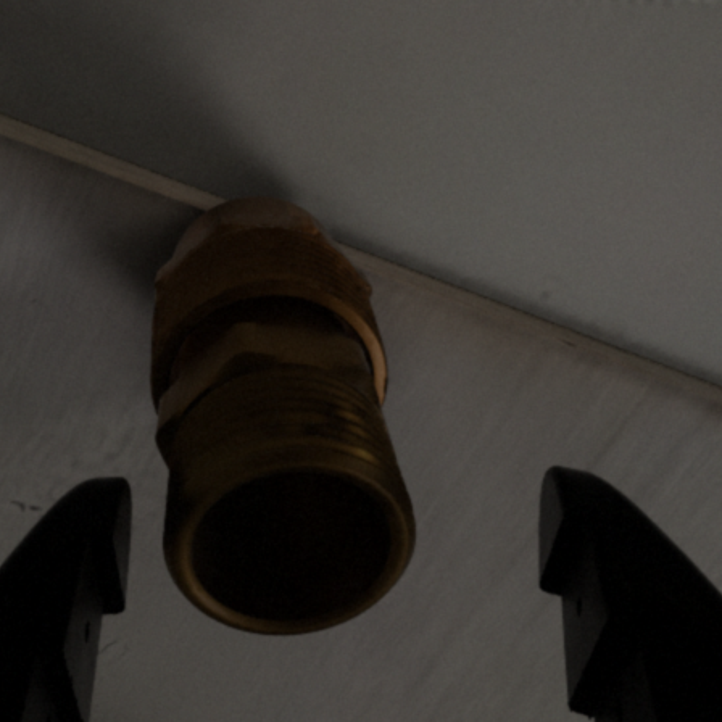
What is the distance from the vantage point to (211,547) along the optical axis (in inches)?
2.93

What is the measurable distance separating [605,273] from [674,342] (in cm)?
2.5

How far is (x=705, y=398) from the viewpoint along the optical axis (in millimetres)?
155

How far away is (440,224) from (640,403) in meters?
0.057

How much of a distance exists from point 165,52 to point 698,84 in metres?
0.099

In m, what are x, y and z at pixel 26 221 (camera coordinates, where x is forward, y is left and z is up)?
(0.107, 0.057, 0.024)

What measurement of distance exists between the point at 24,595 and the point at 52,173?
0.250 ft

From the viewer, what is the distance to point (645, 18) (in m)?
0.122

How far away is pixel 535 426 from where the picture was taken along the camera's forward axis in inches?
5.93

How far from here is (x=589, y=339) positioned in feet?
0.501

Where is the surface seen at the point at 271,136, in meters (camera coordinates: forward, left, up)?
(0.119, 0.016, 0.041)

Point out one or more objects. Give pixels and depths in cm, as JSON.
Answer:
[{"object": "small brass fitting", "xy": [253, 450], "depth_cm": 6.2}]

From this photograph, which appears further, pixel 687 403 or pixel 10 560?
pixel 687 403

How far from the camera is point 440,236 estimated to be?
0.445ft

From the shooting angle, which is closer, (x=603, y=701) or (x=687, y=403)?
(x=603, y=701)

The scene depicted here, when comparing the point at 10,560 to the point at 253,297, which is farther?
the point at 253,297

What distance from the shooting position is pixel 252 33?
0.356 feet

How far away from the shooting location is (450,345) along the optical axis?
137 millimetres
